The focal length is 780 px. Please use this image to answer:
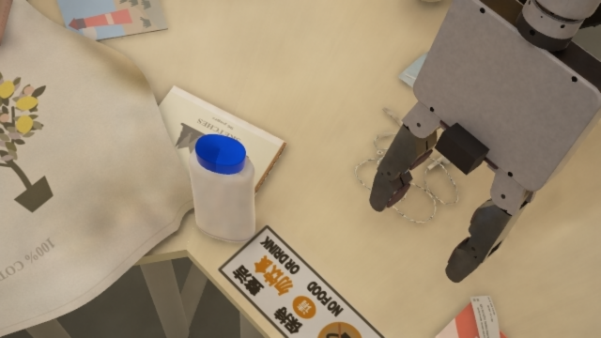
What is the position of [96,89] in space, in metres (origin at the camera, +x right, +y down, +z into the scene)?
(-0.266, -0.103, 1.009)

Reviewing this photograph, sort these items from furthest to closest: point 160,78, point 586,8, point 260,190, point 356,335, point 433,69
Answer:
point 160,78, point 260,190, point 356,335, point 433,69, point 586,8

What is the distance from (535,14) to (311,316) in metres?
0.45

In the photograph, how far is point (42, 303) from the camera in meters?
0.87

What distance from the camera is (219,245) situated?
937mm

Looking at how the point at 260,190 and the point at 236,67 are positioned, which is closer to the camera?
the point at 260,190

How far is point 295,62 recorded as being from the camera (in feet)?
3.48

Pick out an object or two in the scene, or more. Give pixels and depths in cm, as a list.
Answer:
- white bottle (236,218): 86.5 cm
- white printed sticker (279,275): 92.5 cm

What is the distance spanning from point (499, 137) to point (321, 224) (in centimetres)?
31.7

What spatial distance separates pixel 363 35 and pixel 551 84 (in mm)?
484

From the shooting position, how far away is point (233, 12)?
1092 mm

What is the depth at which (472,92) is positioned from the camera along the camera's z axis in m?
0.70

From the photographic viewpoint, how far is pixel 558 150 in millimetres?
658

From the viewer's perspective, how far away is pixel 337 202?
972 mm

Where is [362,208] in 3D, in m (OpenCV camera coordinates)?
(0.077, 0.050, 0.970)

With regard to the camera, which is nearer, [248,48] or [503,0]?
[503,0]

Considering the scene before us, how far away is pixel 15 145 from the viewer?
0.97 metres

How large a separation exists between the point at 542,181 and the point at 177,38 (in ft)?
1.88
